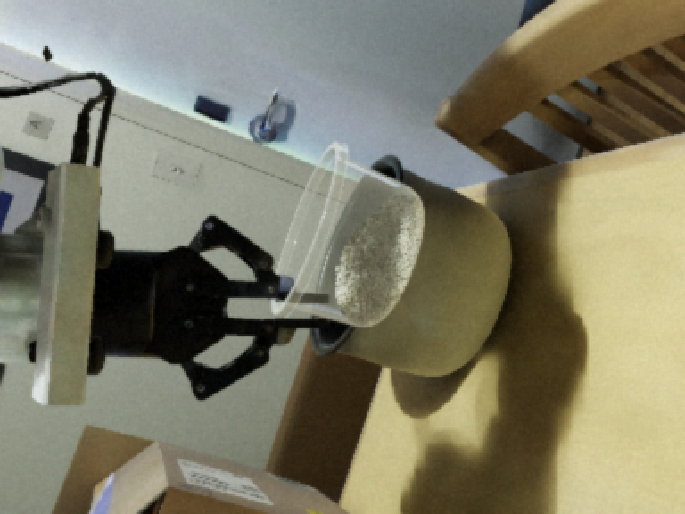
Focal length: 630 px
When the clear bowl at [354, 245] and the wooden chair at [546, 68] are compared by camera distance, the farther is the wooden chair.
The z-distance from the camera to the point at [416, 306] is 63.8 cm.
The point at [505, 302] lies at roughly 67.1 cm from the camera.
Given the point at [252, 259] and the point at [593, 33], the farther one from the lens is the point at [593, 33].
